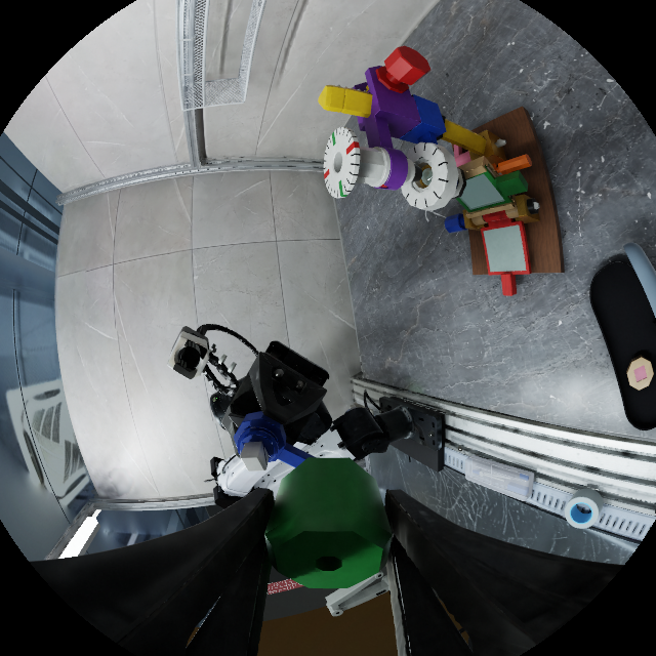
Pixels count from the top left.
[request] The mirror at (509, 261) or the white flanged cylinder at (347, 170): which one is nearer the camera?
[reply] The white flanged cylinder
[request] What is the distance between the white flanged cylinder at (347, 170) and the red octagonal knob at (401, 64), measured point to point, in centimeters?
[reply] About 11.3 cm
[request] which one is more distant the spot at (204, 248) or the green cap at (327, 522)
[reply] The spot at (204, 248)
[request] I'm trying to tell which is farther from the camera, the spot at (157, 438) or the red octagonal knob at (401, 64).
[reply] The spot at (157, 438)
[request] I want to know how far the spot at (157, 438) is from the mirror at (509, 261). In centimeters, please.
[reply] About 87.6 cm
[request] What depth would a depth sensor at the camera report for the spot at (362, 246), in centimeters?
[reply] About 62.2 cm
